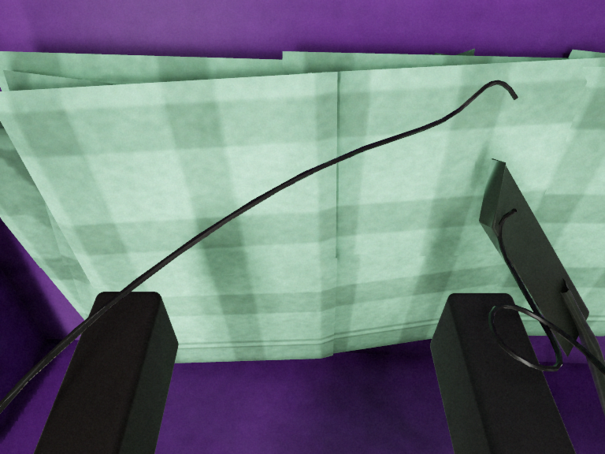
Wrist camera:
The distance between the camera and pixel (569,16) comes out to 5 inches.
Pixel (443,280) sits 7 inches from the camera.
Measured from the camera, pixel (579,414) is 10 inches away.
The picture puts pixel (102,120) at a depth of 5 inches.
Of pixel (421,371) and pixel (100,121), the one with the larger depth is pixel (421,371).
The distance between the lens and pixel (276,387) is 10 inches.
distance from pixel (421,371) to pixel (102,120) is roughly 8 inches
